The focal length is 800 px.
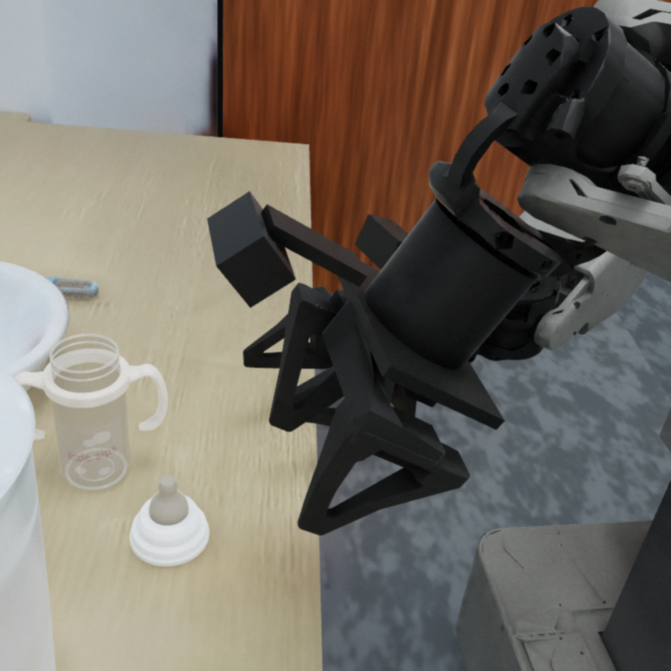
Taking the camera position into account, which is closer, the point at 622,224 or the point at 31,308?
the point at 622,224

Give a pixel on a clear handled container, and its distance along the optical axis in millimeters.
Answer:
[86, 411], 514 millimeters

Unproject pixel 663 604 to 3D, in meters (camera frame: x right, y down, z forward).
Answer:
(0.379, 0.310, 0.925)

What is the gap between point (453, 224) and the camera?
1.089 feet

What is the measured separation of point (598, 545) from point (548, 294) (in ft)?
2.374

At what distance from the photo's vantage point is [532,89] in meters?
0.310

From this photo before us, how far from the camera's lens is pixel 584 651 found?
1048 mm

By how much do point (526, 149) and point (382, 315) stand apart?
0.091 m

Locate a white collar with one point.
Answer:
(143, 531)

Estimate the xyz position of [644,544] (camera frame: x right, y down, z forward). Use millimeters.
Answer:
(371, 252, 964)

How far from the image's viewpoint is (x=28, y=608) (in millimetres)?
317

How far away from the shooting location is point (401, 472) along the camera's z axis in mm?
367

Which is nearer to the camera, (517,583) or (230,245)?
(230,245)

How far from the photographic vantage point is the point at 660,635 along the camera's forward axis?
3.059 feet

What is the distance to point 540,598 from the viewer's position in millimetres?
1112

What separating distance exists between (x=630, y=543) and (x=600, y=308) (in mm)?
688

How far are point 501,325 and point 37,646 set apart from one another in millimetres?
405

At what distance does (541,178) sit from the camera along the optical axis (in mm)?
317

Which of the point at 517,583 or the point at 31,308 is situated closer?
the point at 31,308
